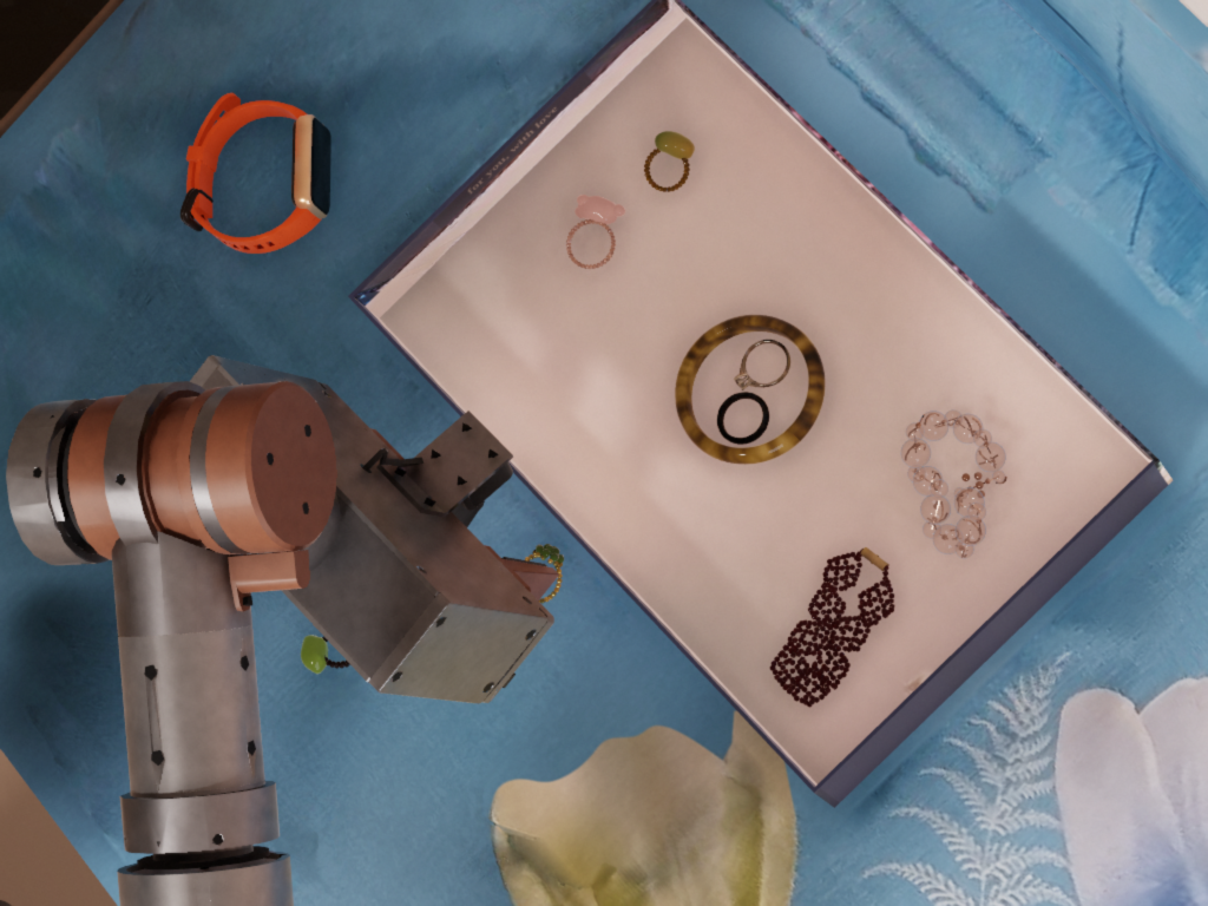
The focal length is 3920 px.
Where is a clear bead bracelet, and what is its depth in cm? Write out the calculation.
Location: (953, 534)
Edges: (919, 493), (998, 470)
Size in pixels = sqrt((998 - 919)^2 + (493 - 470)^2) = 82 px
Real size: about 3.3 cm
Distance = focal length * real size / size in pixels = 3920 * 3.3 / 82 = 157.8 cm
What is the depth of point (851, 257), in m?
1.626
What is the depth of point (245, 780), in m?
1.300
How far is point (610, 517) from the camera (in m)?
1.628
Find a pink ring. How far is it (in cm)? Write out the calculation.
Location: (603, 215)
Edges: (585, 268), (603, 197)
Size in pixels = sqrt((603 - 585)^2 + (268 - 197)^2) = 73 px
Real size: about 3.1 cm
Distance = focal length * real size / size in pixels = 3920 * 3.1 / 73 = 166.5 cm
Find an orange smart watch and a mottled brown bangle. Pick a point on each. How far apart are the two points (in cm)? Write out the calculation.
Orange smart watch: at (312, 172), depth: about 169.3 cm
Mottled brown bangle: at (711, 342), depth: about 162.5 cm
Gap in the image plane: about 18.7 cm
Depth gap = 169.3 - 162.5 = 6.8 cm
Distance = sqrt(gap in the image plane^2 + depth gap^2) = sqrt(18.7^2 + 6.8^2) = 19.9 cm
